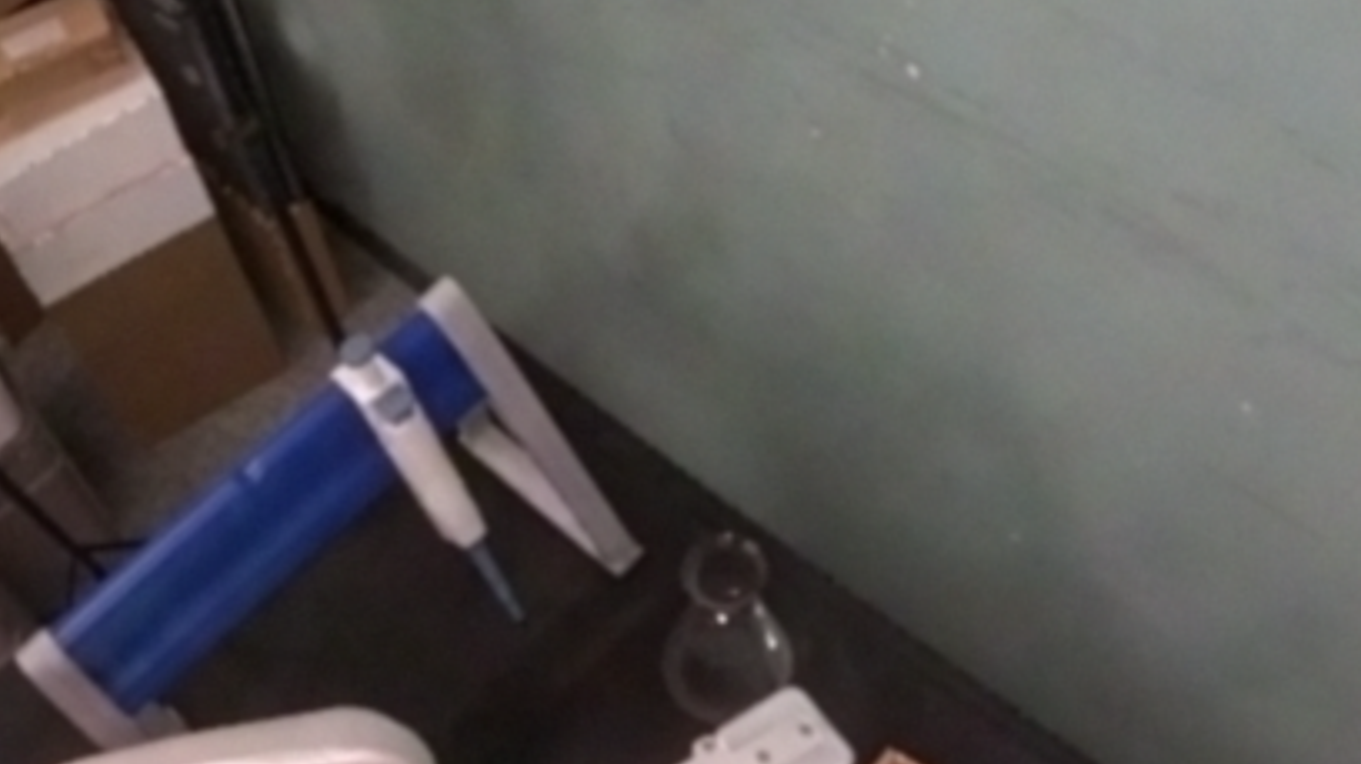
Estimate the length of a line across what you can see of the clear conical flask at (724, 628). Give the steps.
Physical size ~ 6.8 cm
Edges: (673, 628), (783, 628)
Size in the image = 783 - 673 = 110 px
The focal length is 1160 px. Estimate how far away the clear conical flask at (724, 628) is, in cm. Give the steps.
Depth = focal length * physical size / size in the image = 1160 * 6.8 / 110 = 71.7 cm
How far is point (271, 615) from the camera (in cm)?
76.8
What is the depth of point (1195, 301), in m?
0.76
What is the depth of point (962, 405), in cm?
104.1
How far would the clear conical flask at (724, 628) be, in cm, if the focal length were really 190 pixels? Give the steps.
Depth = focal length * physical size / size in the image = 190 * 6.8 / 110 = 11.7 cm
